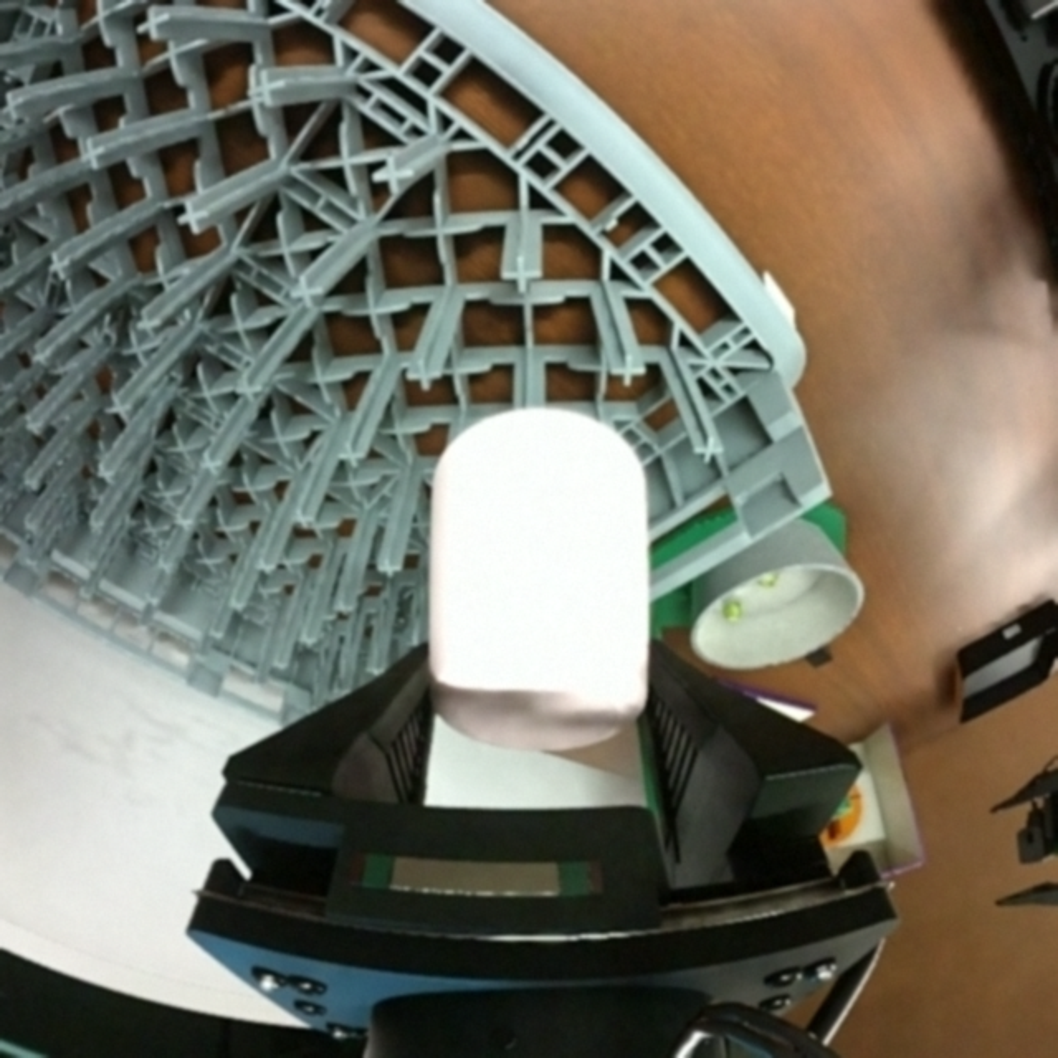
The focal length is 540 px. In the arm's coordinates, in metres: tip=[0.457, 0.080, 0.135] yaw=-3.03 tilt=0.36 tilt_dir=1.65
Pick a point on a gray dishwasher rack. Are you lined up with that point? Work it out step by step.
Gray dishwasher rack: pixel (207, 592)
Spot straight below the gripper: (537, 452)
Offset right in the picture ≈ -0.299 m
Offset up in the picture ≈ -0.217 m
Picture right, in the arm's axes = (cos(yaw), sin(yaw)) = (cos(-3.03), sin(-3.03)) = (-0.994, -0.111)
Picture up, in the arm's axes = (-sin(yaw), cos(yaw)) = (0.111, -0.994)
Move = offset right × picture right + offset up × picture up = -0.299 × (-0.994, -0.111) + (-0.217) × (0.111, -0.994) = (0.273, 0.249) m
Target = tip + move = (0.457, 0.080) + (0.273, 0.249) = (0.730, 0.329) m
Distance to move = √(0.273² + 0.249²) = 0.369 m
Lined up (within 0.02 m)? 0.369 ≥ 0.02, so no
